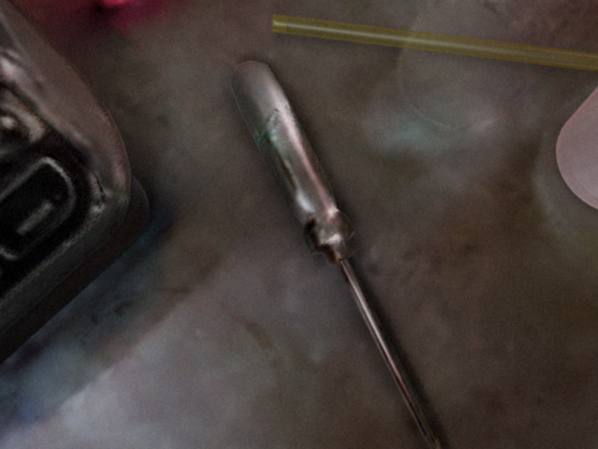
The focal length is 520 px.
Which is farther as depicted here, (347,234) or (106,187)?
(347,234)

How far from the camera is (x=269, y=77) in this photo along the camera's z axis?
0.870ft

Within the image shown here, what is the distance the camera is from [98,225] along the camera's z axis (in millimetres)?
185

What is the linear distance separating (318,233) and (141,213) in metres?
0.09

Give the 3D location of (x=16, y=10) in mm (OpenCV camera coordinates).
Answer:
(-87, -66, 158)

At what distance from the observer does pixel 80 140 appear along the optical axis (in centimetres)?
17.1

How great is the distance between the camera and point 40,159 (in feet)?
0.54

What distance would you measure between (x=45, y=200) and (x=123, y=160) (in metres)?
0.03

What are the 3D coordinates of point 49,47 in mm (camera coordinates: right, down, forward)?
(-78, -55, 162)

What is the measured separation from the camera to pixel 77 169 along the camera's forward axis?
0.17m

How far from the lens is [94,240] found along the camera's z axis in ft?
0.62

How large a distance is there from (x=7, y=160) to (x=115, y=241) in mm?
81

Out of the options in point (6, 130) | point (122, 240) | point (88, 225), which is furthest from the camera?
point (122, 240)

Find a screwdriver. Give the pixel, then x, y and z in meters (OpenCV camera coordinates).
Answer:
[311,189], at (0.006, -0.017, 0.248)

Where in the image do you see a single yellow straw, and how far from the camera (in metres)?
(317, 26), 0.285 metres

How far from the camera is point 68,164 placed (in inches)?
6.66

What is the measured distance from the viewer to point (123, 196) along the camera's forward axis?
0.19 meters

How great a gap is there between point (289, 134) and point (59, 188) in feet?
0.39

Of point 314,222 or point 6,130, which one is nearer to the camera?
point 6,130
